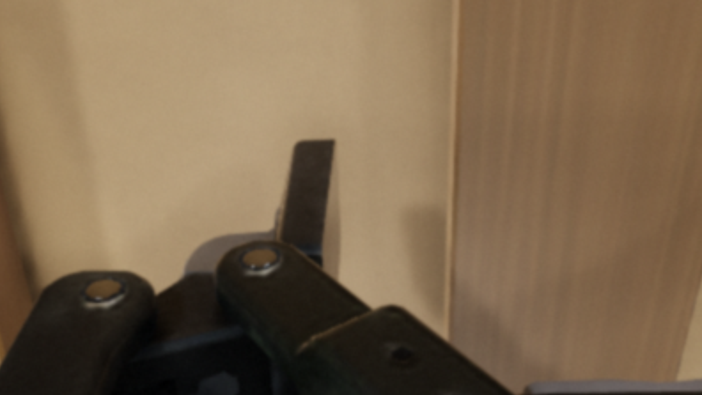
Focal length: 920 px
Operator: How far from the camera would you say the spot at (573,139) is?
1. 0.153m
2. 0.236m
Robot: 1
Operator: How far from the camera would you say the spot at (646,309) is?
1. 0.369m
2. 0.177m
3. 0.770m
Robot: 2
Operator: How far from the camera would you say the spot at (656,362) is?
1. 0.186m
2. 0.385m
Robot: 1
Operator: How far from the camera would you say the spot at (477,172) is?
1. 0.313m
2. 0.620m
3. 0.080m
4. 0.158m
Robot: 4
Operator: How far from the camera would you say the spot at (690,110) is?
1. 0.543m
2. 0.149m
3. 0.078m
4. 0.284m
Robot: 2
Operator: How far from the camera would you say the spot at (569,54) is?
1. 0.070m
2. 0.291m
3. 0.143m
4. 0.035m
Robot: 3
